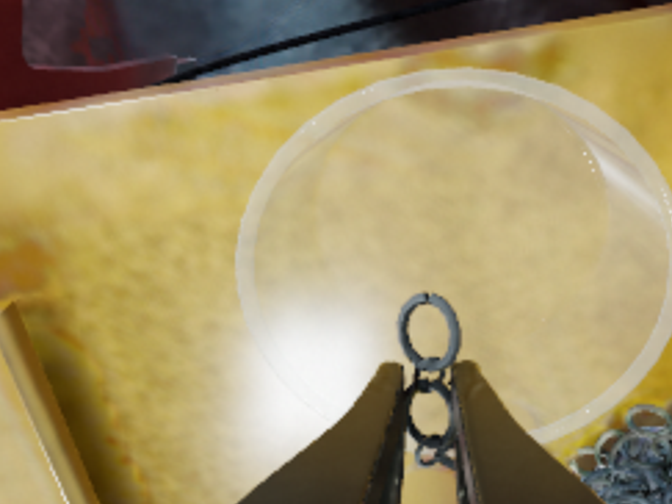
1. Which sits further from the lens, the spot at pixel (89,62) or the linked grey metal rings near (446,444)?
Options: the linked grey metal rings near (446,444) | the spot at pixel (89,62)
the spot at pixel (89,62)
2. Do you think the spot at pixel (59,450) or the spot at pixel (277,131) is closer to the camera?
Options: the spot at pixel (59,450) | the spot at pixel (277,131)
the spot at pixel (277,131)
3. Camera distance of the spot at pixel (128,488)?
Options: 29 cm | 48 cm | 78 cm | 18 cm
29 cm
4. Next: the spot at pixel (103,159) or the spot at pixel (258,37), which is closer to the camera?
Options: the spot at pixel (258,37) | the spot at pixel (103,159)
the spot at pixel (103,159)
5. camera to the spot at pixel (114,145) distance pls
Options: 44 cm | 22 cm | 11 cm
22 cm
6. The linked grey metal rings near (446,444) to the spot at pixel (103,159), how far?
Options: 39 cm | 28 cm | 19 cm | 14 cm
14 cm
